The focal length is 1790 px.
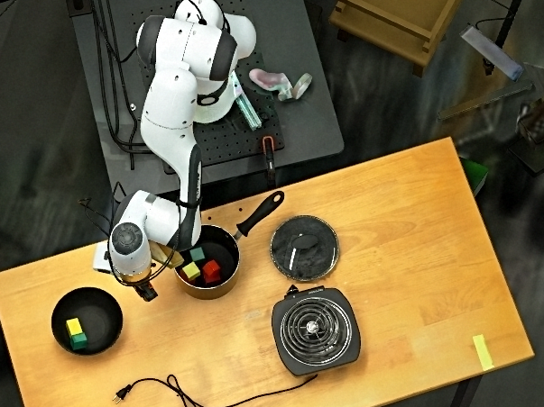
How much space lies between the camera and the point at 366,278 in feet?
14.30

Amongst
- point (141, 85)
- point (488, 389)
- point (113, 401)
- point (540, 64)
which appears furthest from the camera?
point (540, 64)

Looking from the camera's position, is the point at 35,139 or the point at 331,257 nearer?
the point at 331,257

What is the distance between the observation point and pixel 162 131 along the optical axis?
378.7 centimetres

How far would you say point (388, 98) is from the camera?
5323 millimetres

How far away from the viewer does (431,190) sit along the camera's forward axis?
4.44 metres

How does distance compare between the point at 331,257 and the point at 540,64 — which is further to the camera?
the point at 540,64

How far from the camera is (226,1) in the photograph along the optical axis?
4.60 m

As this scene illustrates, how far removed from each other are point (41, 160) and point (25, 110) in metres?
0.17

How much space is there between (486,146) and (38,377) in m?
1.66

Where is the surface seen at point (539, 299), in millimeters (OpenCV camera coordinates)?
(763, 274, 5108)

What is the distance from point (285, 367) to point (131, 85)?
0.84 meters

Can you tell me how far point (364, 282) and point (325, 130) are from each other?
412 millimetres

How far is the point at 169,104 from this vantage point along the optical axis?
375.5 cm

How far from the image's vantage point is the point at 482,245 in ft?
14.40

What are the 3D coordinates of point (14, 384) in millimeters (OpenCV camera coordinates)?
(-722, 511, 5025)

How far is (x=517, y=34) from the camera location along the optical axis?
539.5cm
